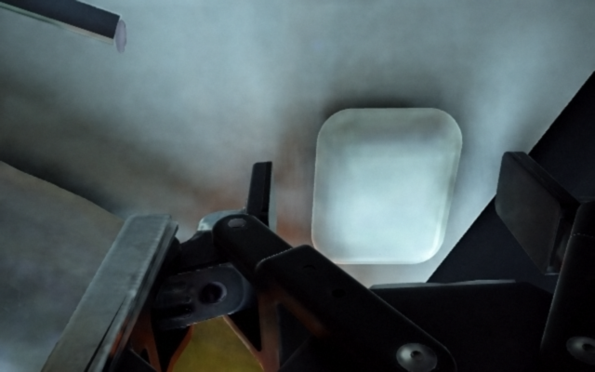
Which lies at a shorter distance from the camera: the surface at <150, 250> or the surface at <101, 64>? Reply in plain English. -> The surface at <150, 250> is nearer the lens.
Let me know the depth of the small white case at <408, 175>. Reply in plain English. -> Its depth is about 150 mm.
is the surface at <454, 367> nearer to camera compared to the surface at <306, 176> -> yes
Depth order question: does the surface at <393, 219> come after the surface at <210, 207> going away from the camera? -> no
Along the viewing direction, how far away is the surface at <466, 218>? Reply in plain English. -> It's roughly 180 mm from the lens.
